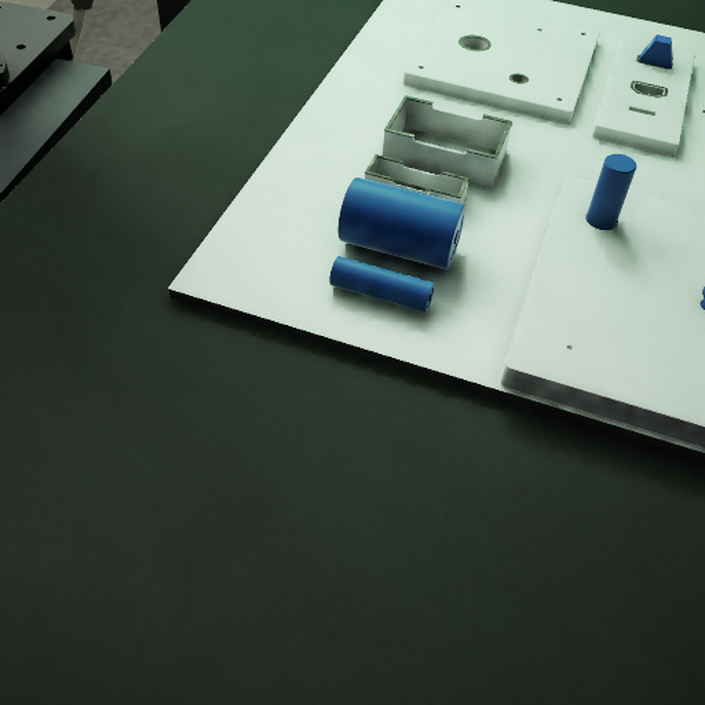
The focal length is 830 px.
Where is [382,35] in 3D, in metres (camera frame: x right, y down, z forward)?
(0.021, -0.221, 0.575)

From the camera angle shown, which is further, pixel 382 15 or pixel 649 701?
pixel 382 15

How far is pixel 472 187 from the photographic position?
46.7 centimetres

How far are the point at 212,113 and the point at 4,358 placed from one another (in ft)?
0.711

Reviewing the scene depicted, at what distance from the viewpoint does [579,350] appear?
0.370 m

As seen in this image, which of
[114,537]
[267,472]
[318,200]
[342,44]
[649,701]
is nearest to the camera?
[649,701]

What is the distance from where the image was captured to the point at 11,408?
0.360 m

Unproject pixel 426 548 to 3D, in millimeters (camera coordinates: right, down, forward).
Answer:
(29, 77, 325)

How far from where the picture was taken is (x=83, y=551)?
12.49 inches

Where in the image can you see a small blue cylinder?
[610, 176]

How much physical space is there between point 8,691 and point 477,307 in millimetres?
256

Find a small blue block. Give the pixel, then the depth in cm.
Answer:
(663,58), 54.4 cm

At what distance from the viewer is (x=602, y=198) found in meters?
0.415

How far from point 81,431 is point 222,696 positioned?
0.427ft

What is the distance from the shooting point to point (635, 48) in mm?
562

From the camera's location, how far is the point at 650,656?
301 millimetres

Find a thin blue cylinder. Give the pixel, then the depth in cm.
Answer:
(375, 276), 39.5 cm

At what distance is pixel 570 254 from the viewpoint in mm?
413

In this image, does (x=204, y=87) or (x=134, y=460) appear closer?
(x=134, y=460)

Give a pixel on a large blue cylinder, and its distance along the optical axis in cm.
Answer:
(365, 226), 40.7 cm

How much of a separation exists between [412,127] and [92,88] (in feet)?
0.684
